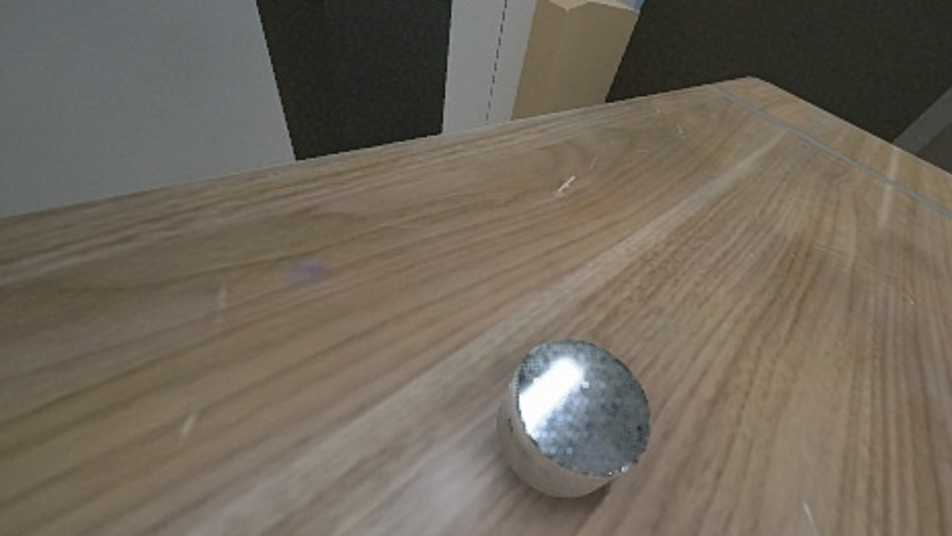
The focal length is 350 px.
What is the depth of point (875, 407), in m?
0.136
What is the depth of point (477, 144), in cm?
18.5
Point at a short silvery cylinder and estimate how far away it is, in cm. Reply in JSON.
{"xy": [559, 422], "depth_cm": 7.7}
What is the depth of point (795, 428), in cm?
11.9
